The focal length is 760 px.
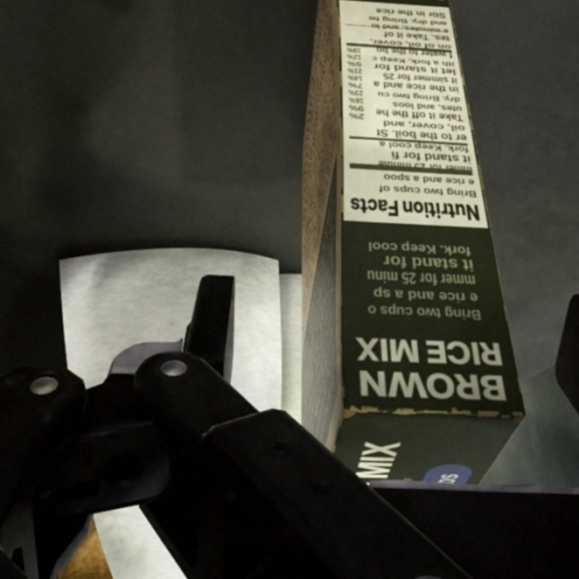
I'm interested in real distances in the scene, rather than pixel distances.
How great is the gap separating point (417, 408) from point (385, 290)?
0.083 feet

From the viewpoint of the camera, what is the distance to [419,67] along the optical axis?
0.189 m

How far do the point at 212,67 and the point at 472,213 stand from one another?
158 millimetres

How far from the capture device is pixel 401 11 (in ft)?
0.665

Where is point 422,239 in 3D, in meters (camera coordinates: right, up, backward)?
(0.027, 0.010, -0.156)

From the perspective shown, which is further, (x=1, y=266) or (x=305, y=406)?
(x=1, y=266)

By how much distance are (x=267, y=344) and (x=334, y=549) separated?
0.268 m

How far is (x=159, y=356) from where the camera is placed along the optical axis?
4.71 inches

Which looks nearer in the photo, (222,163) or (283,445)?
(283,445)

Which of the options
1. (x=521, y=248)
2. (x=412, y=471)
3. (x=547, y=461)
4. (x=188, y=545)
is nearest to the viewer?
(x=188, y=545)

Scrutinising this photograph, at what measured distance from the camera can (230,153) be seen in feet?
1.058

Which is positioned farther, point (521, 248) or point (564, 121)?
point (521, 248)

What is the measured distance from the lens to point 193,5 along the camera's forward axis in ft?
0.871

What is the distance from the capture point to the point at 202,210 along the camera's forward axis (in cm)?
35.2

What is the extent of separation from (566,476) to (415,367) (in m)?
1.035

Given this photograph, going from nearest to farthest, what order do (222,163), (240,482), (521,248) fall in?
(240,482)
(222,163)
(521,248)

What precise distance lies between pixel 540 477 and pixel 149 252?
32.95 inches

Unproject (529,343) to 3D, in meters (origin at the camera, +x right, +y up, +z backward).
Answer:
(0.138, -0.031, -0.440)

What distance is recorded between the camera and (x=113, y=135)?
12.40 inches

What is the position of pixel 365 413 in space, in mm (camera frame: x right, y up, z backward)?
(13, -22, -133)

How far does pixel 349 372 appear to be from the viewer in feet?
0.448

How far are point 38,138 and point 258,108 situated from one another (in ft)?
0.307

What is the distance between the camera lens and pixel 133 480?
11.7 cm
